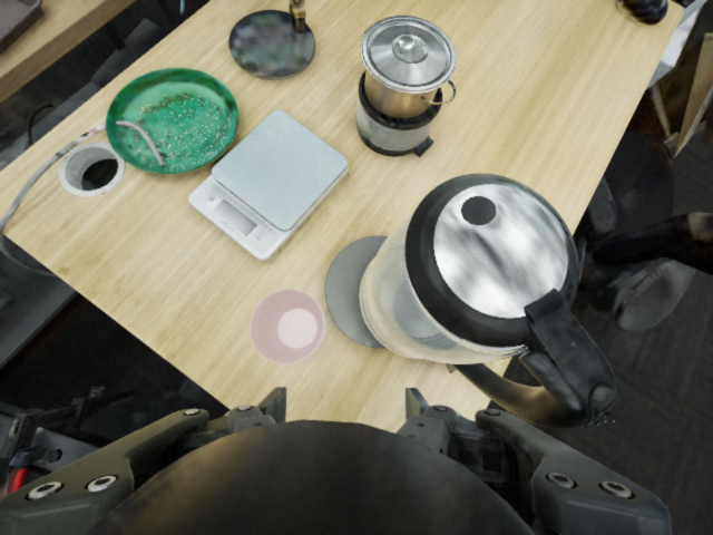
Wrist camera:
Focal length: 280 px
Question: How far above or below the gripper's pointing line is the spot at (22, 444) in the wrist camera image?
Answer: 10cm down

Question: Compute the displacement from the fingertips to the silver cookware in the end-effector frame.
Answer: 7cm right / 37cm up / 14cm forward

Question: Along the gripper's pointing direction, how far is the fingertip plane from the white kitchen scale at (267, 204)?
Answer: 21cm

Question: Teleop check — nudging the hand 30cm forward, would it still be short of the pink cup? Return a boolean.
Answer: False

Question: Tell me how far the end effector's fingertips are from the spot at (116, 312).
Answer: 38cm

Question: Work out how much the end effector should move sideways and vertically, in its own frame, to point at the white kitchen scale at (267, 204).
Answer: 12cm left / 20cm up

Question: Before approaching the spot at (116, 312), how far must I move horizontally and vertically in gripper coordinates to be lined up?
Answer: 31cm left / 5cm up

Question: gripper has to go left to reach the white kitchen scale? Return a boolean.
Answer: True

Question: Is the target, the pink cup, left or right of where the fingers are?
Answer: Left

